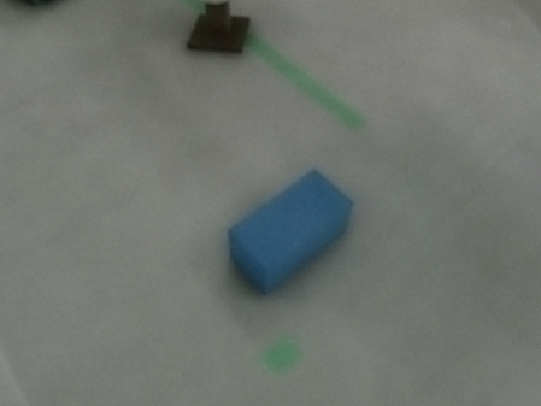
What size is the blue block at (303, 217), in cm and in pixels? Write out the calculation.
Real size ≈ 8.8 cm
Opposite edges: (239, 268), (339, 190)
Apparent size = √((339 − 239)² + (268 − 190)²) = 127 px
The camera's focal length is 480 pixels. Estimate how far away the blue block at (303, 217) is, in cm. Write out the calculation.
Distance = focal length × real size ÷ apparent size = 480 × 8.8 ÷ 127 = 33.3 cm
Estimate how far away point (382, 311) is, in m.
0.30
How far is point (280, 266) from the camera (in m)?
0.30
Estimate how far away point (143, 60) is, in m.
0.50
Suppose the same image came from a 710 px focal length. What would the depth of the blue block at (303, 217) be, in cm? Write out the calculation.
Distance = focal length × real size ÷ apparent size = 710 × 8.8 ÷ 127 = 49.2 cm
